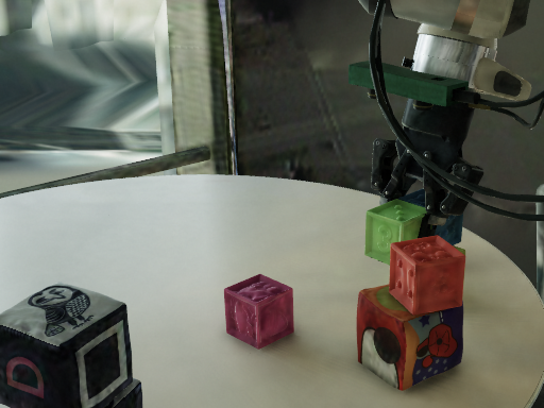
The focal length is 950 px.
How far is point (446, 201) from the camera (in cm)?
102.7
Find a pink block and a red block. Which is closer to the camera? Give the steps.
Pink block: pixel (264, 302), depth: about 100.0 cm
Red block: pixel (440, 268), depth: about 90.3 cm
Compare the depths: 90.3 < 100.0
Closer to the camera: red block
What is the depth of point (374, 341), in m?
0.94
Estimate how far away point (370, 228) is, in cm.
106.5
